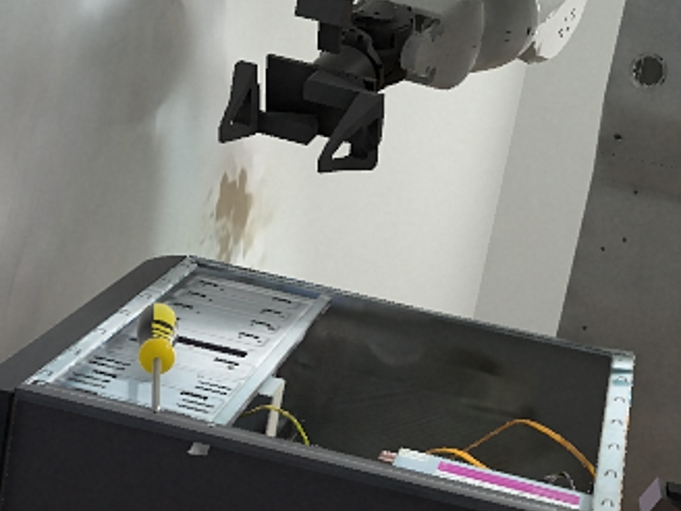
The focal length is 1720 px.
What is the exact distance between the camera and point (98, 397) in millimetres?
1091

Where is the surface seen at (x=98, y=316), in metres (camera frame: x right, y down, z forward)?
(-0.178, 0.045, 1.257)

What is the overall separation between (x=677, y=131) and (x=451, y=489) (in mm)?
573

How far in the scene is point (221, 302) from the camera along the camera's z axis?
1.391m

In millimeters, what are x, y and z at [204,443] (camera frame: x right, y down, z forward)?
(-84, 116, 1057)

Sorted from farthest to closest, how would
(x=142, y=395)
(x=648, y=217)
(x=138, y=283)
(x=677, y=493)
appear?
(x=648, y=217) > (x=138, y=283) > (x=677, y=493) > (x=142, y=395)

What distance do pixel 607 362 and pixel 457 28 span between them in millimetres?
387

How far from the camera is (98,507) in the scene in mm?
1082

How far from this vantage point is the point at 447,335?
143.6 cm

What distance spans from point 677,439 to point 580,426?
212mm

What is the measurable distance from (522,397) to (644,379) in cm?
21.4

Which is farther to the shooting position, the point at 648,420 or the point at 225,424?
the point at 648,420

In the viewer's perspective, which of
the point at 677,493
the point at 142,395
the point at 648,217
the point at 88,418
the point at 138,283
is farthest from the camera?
the point at 648,217

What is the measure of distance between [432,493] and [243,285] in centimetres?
45.4

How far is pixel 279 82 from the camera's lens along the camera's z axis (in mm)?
1498

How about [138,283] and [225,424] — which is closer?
[225,424]

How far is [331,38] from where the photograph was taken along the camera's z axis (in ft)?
4.826

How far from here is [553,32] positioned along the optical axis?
192.3cm

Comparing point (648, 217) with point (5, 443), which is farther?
point (648, 217)

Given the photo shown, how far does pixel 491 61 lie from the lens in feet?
5.779

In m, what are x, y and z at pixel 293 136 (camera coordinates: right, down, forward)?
(-0.041, -0.104, 1.494)

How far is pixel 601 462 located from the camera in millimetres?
1140

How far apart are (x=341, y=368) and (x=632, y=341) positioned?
0.303 meters
